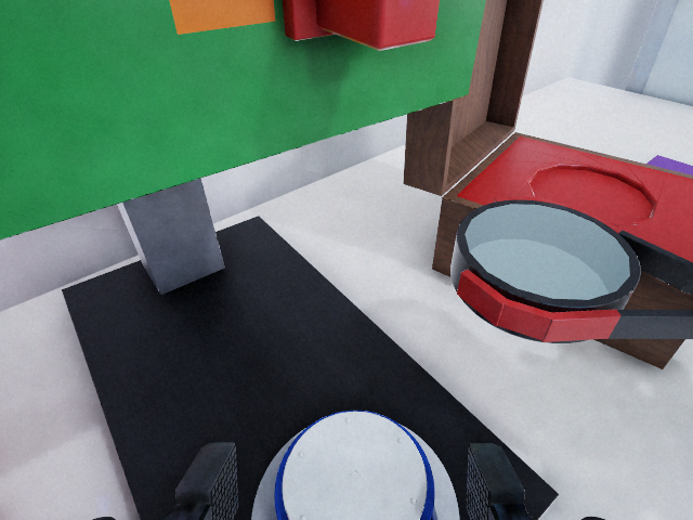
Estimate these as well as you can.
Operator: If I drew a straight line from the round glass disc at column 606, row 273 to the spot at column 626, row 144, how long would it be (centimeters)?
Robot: 30.3
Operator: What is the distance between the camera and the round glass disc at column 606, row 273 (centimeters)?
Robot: 11.8
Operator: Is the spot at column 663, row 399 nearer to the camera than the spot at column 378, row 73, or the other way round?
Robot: spot at column 378, row 73
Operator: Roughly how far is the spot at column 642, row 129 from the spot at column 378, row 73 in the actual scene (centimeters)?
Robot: 41.5
